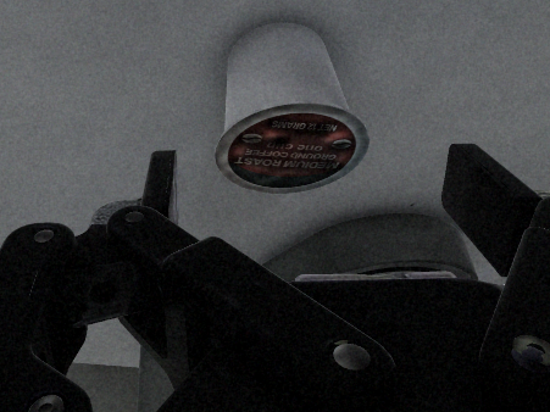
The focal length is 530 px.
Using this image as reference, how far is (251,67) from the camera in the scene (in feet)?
0.559

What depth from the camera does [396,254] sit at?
294 mm

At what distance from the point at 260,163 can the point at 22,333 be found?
0.106 m

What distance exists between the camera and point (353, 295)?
0.321ft

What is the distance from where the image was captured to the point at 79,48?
0.588 ft

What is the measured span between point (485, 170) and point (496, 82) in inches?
3.71

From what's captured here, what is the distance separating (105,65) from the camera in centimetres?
18.8

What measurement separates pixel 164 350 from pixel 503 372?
64 mm

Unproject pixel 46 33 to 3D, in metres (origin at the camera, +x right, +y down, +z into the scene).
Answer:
(-0.081, -0.061, 0.172)

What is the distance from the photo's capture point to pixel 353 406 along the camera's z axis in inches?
2.86

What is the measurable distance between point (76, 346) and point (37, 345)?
27 millimetres

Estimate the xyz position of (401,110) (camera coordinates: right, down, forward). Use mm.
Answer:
(53, -43, 232)

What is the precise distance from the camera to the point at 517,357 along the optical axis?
0.079 metres

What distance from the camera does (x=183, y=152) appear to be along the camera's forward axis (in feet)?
0.793
